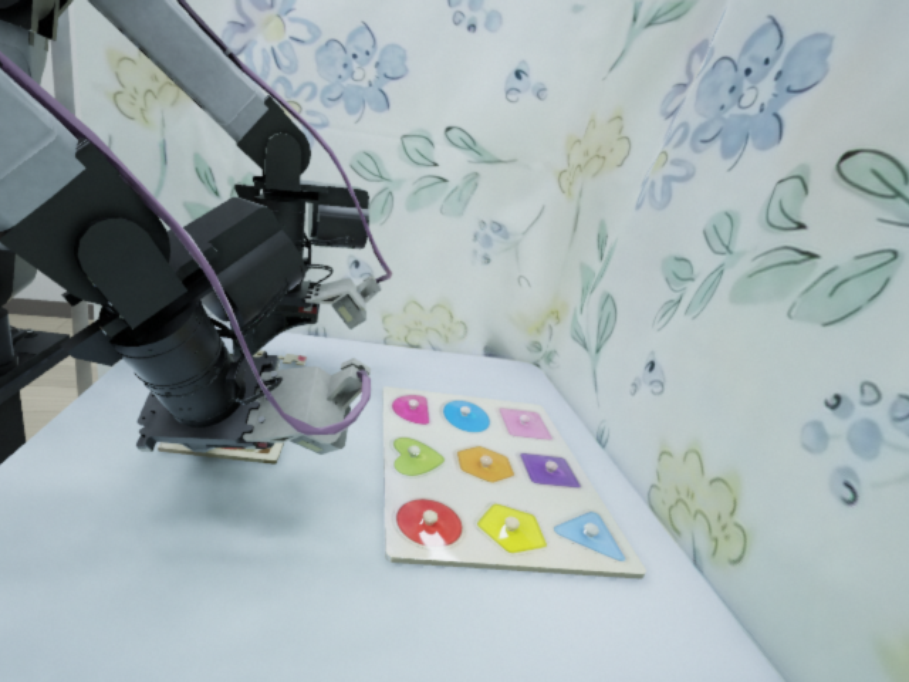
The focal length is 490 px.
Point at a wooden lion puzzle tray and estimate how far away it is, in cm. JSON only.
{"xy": [235, 456], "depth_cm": 46.7}
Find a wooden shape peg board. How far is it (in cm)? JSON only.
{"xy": [448, 452], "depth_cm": 52.4}
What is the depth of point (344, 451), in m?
0.515
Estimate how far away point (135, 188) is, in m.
0.246
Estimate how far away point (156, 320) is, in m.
0.290
